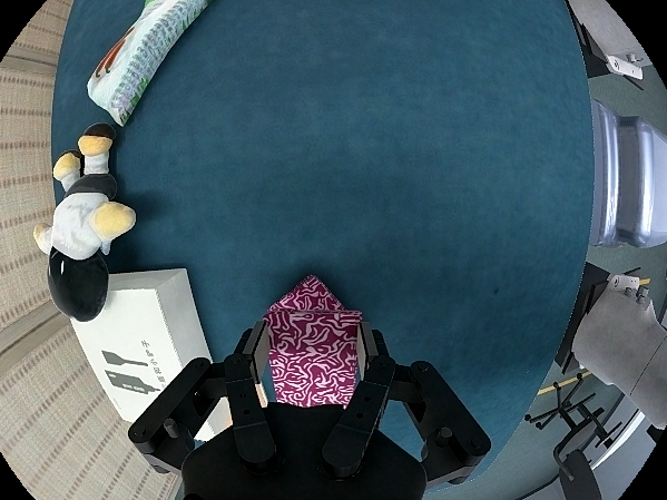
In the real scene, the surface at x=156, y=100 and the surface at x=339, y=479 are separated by 0.30 m, point to point.
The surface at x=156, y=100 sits 0.18 m from the camera.
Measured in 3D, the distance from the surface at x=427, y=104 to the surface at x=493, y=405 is 0.42 m.
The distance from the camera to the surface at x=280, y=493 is 0.05 m.
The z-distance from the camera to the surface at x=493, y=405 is 0.30 m.
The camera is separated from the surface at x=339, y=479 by 0.06 m.
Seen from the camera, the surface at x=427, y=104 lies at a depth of 0.19 m.
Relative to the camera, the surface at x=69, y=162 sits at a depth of 0.16 m.
